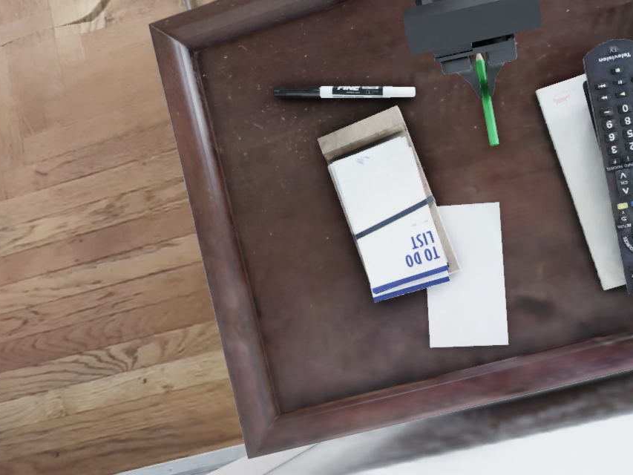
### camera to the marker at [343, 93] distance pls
833 millimetres

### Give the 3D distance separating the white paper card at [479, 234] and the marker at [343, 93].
182 millimetres

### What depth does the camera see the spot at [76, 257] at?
1621 millimetres

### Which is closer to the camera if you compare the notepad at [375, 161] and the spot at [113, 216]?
the notepad at [375, 161]

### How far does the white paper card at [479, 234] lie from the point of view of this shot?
801 millimetres

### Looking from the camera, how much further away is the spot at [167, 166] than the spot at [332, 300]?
769 millimetres

